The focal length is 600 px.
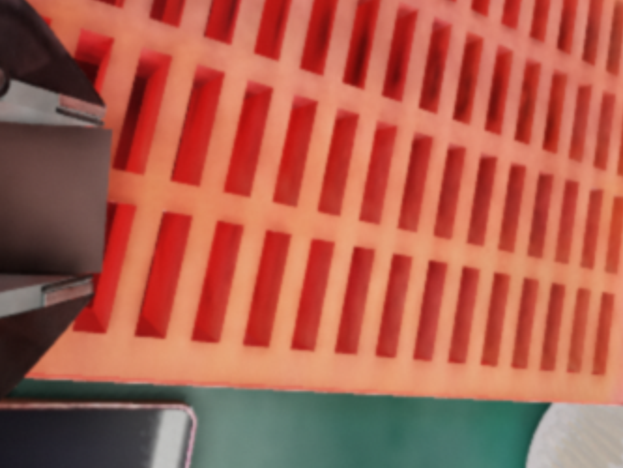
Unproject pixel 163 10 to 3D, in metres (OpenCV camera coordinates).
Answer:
(-0.056, -0.087, 0.233)

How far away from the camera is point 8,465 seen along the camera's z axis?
22.1cm

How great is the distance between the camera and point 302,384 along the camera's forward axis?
217mm

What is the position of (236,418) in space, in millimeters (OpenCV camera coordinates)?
(-28, 74, 261)

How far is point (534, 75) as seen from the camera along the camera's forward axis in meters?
0.26

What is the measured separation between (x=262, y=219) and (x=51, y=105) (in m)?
0.08

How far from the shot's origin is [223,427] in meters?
0.26

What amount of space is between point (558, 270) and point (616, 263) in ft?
0.14

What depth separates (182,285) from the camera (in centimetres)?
19.8

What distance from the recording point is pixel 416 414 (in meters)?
0.30

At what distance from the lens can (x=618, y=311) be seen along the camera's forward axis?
0.926 feet

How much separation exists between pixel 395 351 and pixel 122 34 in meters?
0.15

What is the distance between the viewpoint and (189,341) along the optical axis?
0.658 feet

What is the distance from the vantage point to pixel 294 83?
208mm

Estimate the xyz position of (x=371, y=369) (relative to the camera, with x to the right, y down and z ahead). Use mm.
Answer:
(24, 49, 228)

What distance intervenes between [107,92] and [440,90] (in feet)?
0.41
